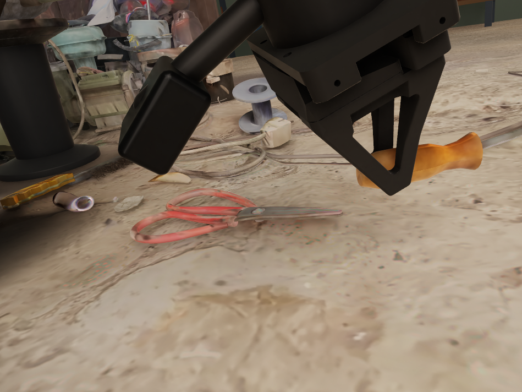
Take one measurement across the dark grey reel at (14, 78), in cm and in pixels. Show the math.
Real size ≈ 22.0 cm
Opposite edges: (0, 20), (39, 178)
Apparent size = √((39 − 0)² + (178 − 20)²) = 163 px
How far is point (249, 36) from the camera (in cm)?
22.1
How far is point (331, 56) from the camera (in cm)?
14.2
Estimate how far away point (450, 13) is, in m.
0.15
